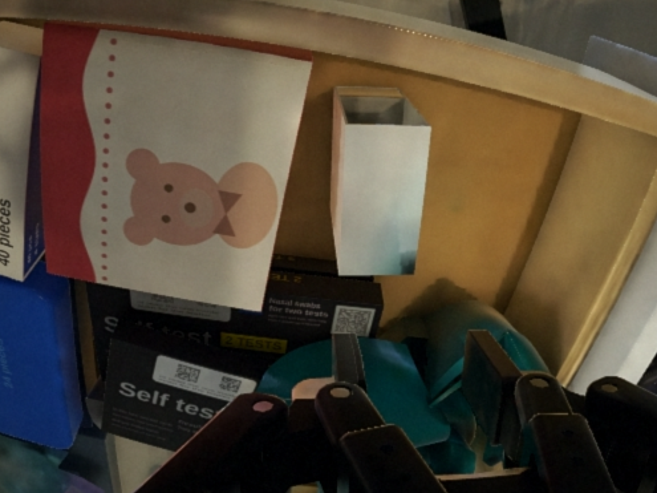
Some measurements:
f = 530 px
Operator: Tell me how far it is between the green purple packet at 40,492 and the white open box at 377,170. Report lengths in metres. Answer in JSON.
Robot: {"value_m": 0.376}
Operator: From the spot at pixel 528,166, how far is the spot at pixel 19,242? Report lengths in metres. Answer in JSON.
Robot: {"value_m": 0.303}
Operator: Checking: how far is the green purple packet at 40,492 from my camera right now? Report lengths in metres. Answer in JSON.
Robot: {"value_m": 0.359}
Operator: distance from the spot at pixel 250,330 to the spot at pixel 264,69? Report lengths in metres. Answer in JSON.
Robot: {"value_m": 0.165}
Operator: closer one? the white open box at 377,170 / the spot at pixel 250,330
Answer in JSON.
Robot: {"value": "white open box at 377,170"}
Operator: which is nearer, the spot at pixel 138,1 or the spot at pixel 264,69
Answer in JSON.
Robot: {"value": "spot at pixel 138,1"}
Operator: Need to know the nearer one: the spot at pixel 134,259 or the spot at pixel 528,166. Answer in JSON.
Robot: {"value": "spot at pixel 134,259"}
Operator: What's the depth to the spot at pixel 19,242? Report lengths in metres. Answer in JSON.
Robot: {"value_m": 0.256}
